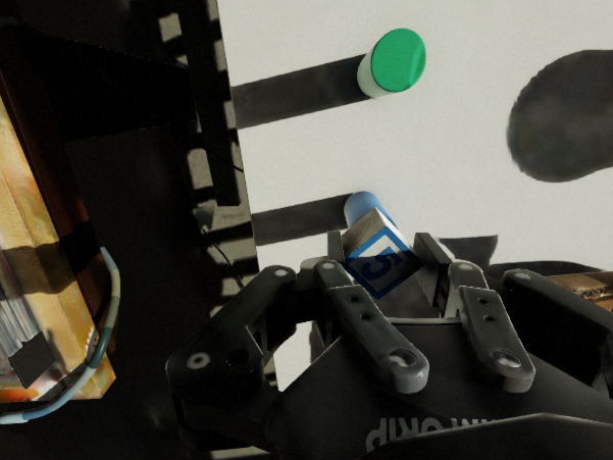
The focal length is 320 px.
distance from camera to the spot at <573, 367>, in m?
It's roughly 0.101 meters from the lens.

Please tell me the depth of the green cylinder near <394, 69> as seen from the camera. I need it in m.
The camera is 0.164 meters from the green cylinder near <394, 69>.

Depth of the spot at <592, 310> from the viewer, in m?
About 0.097 meters from the camera.

I'm trying to tell which is farther from the camera, the spot at <603, 66> or the spot at <254, 285>.
I think the spot at <603, 66>.

what depth is the spot at <462, 290> at
I need it in m.
I'd say 0.101 meters.

